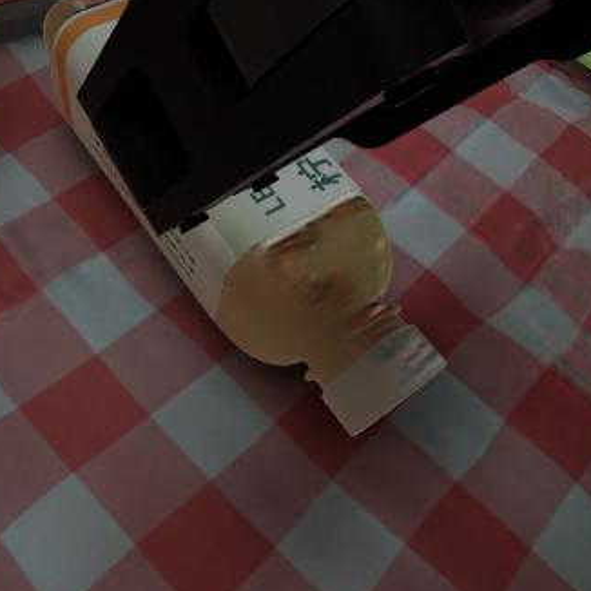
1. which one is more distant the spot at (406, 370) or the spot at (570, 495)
spot at (570, 495)
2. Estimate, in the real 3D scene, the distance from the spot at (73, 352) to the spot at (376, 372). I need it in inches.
4.3
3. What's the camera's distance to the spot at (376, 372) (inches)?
7.5
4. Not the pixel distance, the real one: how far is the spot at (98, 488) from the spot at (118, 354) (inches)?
1.9
